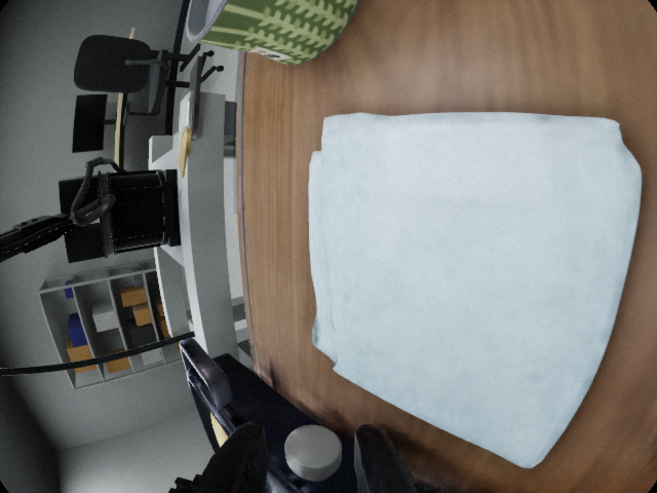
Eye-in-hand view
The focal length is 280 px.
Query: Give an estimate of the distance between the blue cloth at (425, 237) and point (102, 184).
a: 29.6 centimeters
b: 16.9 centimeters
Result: a
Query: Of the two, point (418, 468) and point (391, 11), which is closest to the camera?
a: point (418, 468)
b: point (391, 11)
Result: b
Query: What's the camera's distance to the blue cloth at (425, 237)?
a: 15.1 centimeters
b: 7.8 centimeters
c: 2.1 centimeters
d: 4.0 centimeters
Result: b
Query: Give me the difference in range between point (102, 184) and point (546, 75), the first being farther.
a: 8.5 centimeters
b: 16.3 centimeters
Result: b
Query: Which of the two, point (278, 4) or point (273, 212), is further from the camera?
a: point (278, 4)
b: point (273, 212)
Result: b
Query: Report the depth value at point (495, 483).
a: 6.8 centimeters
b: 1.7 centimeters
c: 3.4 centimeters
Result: a
